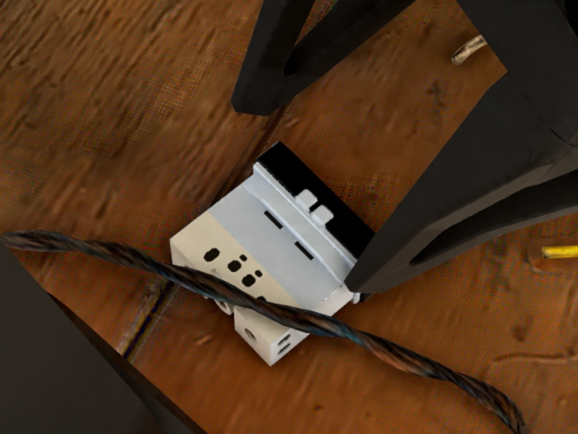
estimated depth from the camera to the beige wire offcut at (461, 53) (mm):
452
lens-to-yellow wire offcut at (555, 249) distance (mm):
421
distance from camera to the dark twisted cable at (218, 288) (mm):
380
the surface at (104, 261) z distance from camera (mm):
406
